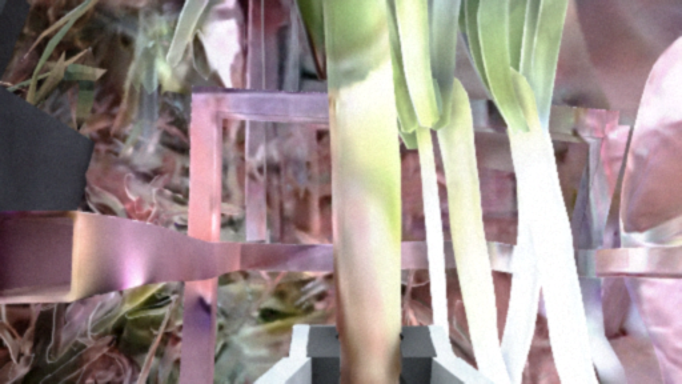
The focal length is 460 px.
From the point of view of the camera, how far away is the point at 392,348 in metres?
0.13

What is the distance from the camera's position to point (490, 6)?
318 mm

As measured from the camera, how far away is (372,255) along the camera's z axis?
0.13 m

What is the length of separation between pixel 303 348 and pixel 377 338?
0.070ft

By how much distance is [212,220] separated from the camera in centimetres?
35.7

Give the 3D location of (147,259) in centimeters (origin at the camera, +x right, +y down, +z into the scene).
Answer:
(-6.9, 2.4, 16.3)

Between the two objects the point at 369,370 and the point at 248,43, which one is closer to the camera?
the point at 369,370

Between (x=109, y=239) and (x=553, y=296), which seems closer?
(x=109, y=239)

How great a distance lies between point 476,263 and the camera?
33.6 centimetres

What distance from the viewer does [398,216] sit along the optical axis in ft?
0.45

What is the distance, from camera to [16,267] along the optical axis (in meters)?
0.12

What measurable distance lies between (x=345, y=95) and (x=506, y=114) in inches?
8.81

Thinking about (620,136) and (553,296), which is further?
(620,136)

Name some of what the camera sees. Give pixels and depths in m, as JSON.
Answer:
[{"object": "long green onion", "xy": [422, 36], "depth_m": 0.327}, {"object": "rack", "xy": [47, 263], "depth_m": 0.136}]

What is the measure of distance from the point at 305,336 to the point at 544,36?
11.14 inches

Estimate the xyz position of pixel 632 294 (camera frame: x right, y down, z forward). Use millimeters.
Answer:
(235, 82, 370)

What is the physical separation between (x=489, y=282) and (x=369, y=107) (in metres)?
0.24

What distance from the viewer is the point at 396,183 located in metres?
0.14
